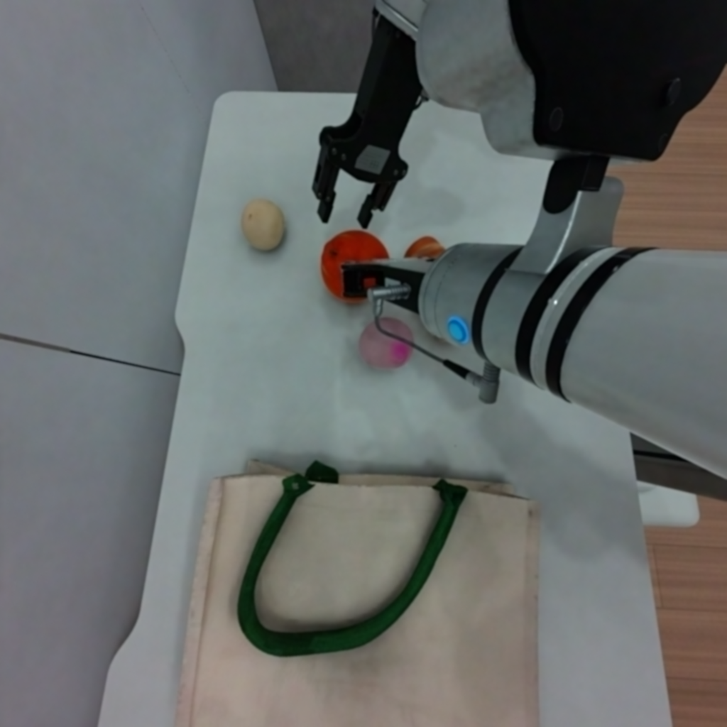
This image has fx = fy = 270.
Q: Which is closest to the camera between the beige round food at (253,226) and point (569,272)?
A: point (569,272)
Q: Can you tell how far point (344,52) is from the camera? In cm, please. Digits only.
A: 66.5
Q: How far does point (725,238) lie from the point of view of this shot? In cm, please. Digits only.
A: 119.6
